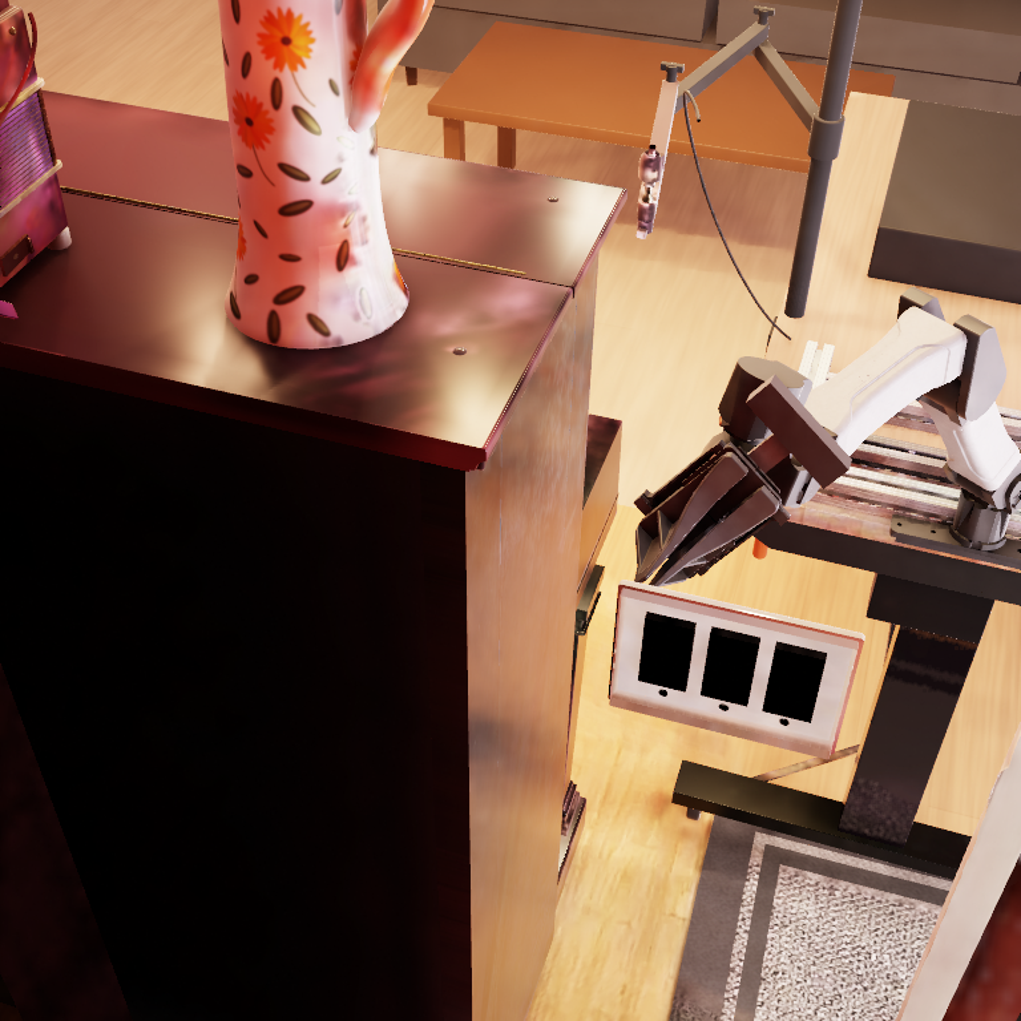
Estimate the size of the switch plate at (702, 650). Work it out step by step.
Physical size ≈ 17.2 cm
Opposite edges: (613, 643), (849, 697)
Apparent size = sqrt((849 - 613)^2 + (697 - 643)^2) = 242 px
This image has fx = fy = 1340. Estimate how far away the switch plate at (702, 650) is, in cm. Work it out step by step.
Depth = focal length * physical size / apparent size = 1340 * 17.2 / 242 = 95.2 cm
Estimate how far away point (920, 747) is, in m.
1.887
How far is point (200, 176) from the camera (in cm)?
121.9
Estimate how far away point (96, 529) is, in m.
1.149
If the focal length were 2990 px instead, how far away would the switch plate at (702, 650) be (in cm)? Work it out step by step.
Depth = focal length * physical size / apparent size = 2990 * 17.2 / 242 = 212.5 cm
